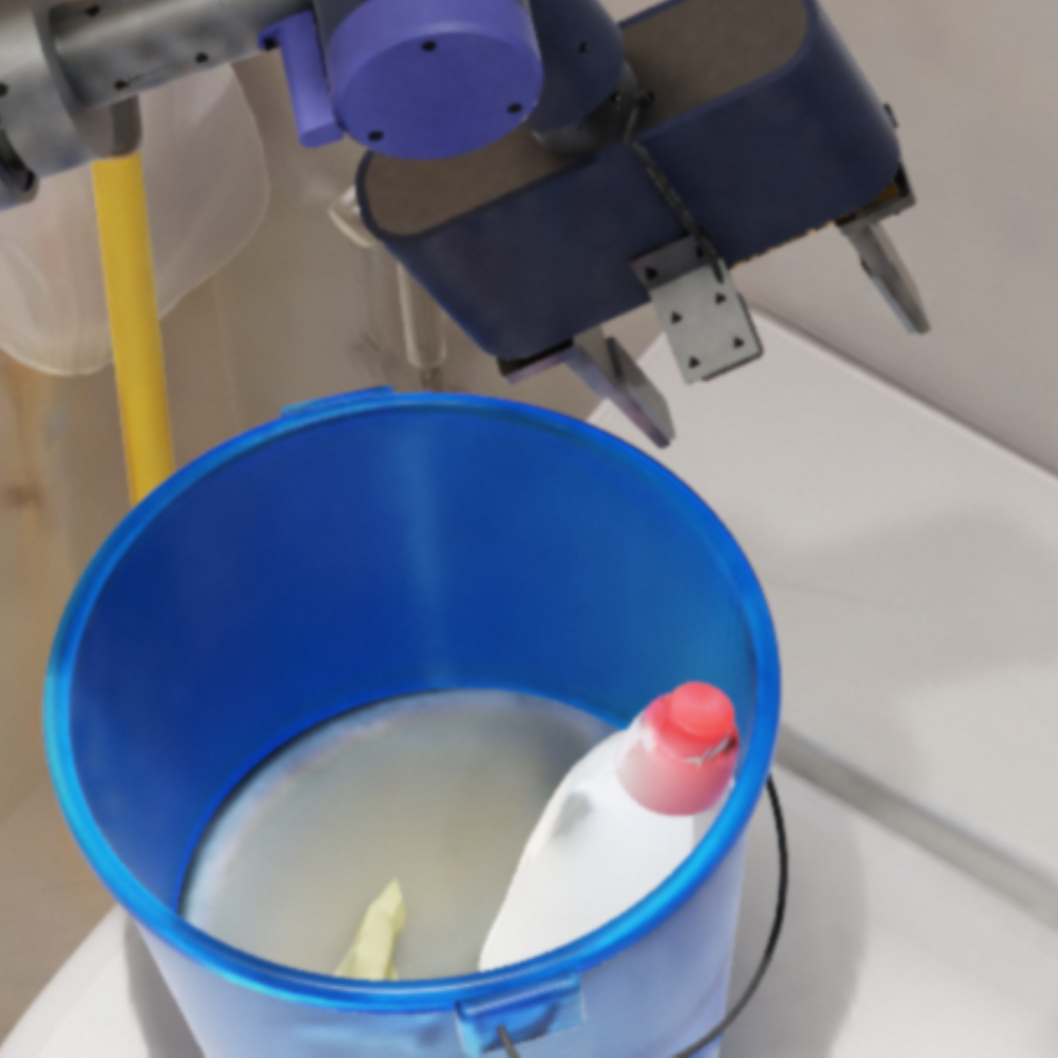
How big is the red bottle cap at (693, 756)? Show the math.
True size ≈ 4.0 cm
Endpoints: (636, 718), (729, 781)
Size in pixels = √((729 − 636)² + (781 − 718)²) = 112 px
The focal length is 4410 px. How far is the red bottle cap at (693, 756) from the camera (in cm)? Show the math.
Depth = focal length × true size ÷ size in pixels = 4410 × 4.0 ÷ 112 = 157.5 cm
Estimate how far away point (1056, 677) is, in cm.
187.2
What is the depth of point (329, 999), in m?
1.506
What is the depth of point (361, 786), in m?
1.749
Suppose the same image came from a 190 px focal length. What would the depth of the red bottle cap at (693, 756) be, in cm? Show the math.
Depth = focal length × true size ÷ size in pixels = 190 × 4.0 ÷ 112 = 6.8 cm
